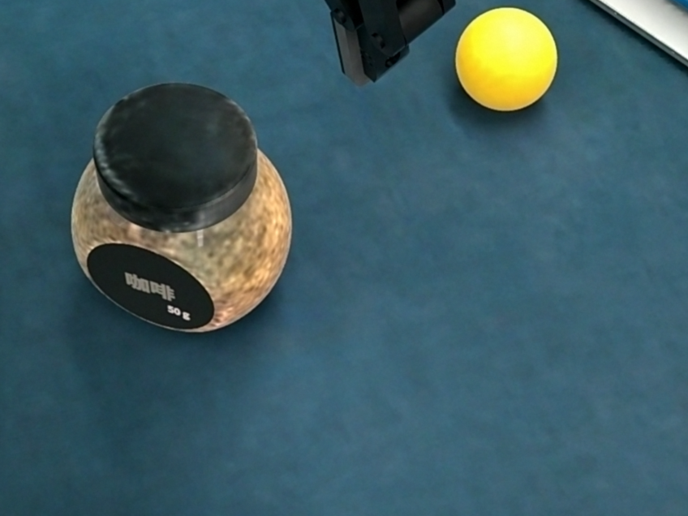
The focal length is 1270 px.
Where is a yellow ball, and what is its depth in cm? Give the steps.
Position in the image: (491, 45)
Edges: (506, 8), (506, 110)
Size in pixels = 110 - 8 = 102 px
Real size ~ 5.0 cm
Depth = focal length * real size / size in pixels = 1270 * 5.0 / 102 = 62.3 cm
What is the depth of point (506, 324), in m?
0.590
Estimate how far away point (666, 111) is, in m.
0.668
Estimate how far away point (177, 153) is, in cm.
50.2
